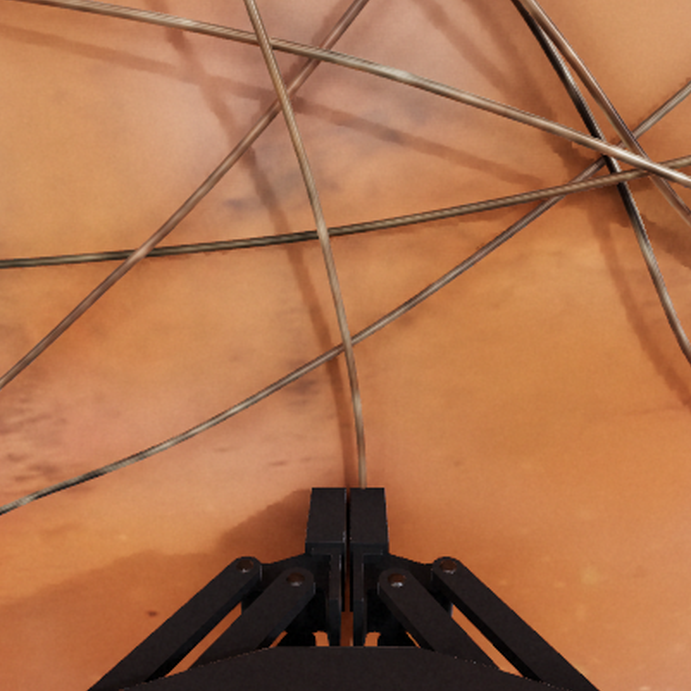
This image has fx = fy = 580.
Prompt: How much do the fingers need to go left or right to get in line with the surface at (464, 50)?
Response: From here, 2.2 cm right.

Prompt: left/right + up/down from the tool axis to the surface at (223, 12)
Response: Just 2.3 cm left and 10.5 cm up.

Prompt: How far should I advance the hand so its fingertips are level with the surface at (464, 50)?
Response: Around 0.5 cm to go.

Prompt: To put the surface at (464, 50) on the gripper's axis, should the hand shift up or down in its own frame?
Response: It's up.

